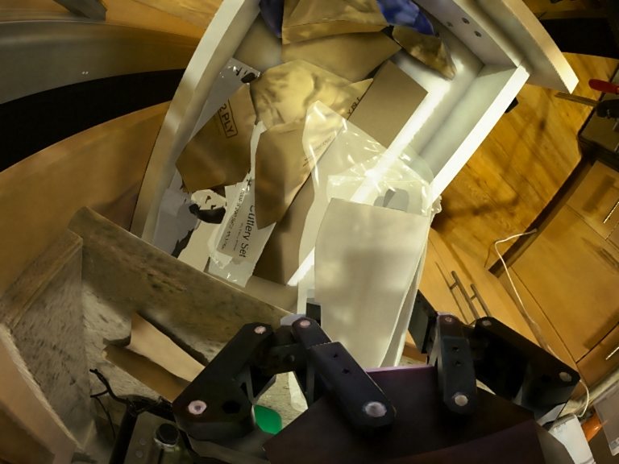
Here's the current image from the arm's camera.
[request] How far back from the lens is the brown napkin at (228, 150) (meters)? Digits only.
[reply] 0.261
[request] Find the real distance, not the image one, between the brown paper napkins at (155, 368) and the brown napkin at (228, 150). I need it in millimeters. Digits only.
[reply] 238
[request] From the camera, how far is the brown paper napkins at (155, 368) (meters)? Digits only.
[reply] 0.250
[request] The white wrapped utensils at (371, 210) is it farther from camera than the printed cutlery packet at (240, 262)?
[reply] nope
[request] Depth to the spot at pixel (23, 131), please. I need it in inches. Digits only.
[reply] 4.9
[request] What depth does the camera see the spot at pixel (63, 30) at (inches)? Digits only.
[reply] 4.4
